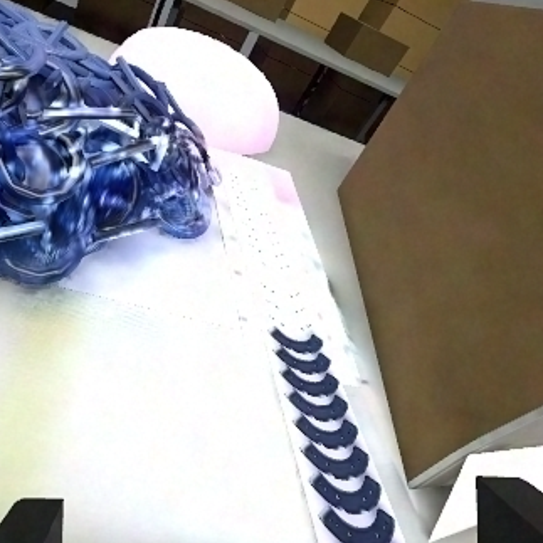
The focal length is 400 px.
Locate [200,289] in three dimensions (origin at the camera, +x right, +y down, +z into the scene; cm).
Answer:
(-7.1, 1.4, 38.1)

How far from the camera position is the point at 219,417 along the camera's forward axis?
1.003 ft

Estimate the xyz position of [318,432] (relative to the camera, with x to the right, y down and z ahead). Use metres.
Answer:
(0.028, 0.116, 0.343)

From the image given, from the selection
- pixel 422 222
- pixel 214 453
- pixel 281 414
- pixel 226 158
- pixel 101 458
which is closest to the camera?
pixel 101 458

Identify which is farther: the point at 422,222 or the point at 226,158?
the point at 226,158

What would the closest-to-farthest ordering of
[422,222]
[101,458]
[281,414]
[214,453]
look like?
[101,458], [214,453], [281,414], [422,222]

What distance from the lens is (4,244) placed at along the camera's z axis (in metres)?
0.26

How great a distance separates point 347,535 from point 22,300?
0.866 feet

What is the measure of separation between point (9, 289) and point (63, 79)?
0.17m

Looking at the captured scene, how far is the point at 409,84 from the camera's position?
2.059 feet

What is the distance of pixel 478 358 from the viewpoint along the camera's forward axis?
1.126 feet

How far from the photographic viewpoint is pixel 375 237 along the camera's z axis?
553 mm

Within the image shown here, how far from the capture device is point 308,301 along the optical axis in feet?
1.49

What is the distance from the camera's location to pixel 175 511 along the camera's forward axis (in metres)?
0.25

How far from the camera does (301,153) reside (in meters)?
0.82

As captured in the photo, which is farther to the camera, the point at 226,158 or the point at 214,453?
the point at 226,158

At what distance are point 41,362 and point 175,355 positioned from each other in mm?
99

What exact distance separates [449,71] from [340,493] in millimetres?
488

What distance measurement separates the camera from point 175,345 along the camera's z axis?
324 mm

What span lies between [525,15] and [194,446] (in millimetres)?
504

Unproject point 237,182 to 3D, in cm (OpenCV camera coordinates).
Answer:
(-5.3, -13.2, 56.6)

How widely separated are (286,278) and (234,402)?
172mm
